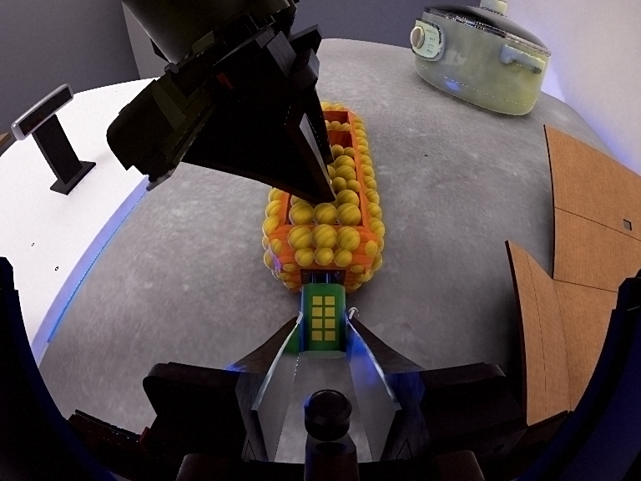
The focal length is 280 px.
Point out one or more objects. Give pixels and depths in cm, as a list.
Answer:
- electric pot (494, 80): 31.4 cm
- green block (323, 316): 12.8 cm

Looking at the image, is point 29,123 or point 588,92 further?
point 588,92

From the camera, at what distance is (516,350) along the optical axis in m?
0.14

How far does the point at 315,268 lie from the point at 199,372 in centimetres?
9.2

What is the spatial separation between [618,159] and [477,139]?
1.631 ft

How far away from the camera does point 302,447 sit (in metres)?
0.12

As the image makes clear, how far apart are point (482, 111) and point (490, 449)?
0.47 metres

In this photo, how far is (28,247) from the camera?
0.619 feet

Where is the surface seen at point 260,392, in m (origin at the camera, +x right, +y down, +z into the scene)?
(-0.017, 0.043, 0.070)

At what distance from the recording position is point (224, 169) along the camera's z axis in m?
0.11

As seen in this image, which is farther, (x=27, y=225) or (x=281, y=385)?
(x=27, y=225)

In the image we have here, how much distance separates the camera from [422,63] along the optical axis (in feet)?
1.28

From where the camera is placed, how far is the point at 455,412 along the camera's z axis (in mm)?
50

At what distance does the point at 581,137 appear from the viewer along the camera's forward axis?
38.4 cm

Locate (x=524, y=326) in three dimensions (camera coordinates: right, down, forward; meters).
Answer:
(0.104, 0.044, 0.111)

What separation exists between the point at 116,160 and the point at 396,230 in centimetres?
33.4

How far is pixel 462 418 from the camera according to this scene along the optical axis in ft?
0.16
